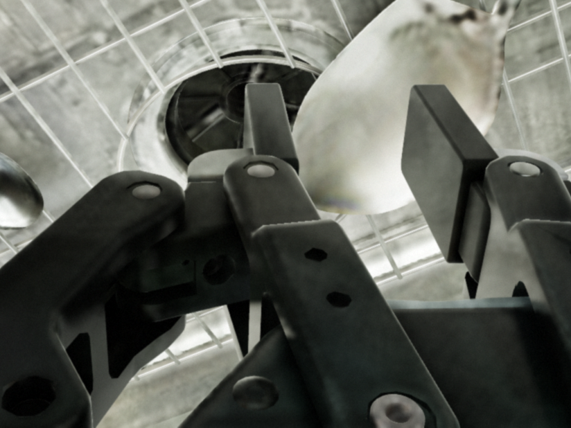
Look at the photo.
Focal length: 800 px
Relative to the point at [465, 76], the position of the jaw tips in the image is lower.
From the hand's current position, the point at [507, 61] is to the right.
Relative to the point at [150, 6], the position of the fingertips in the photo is lower.
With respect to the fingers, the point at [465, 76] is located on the right.
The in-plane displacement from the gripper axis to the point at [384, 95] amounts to 5 cm to the right and 6 cm down.
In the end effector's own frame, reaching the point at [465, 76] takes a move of 8 cm to the right, 5 cm down and 15 cm forward.
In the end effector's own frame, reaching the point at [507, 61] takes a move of 12 cm to the right, 6 cm down and 19 cm forward.
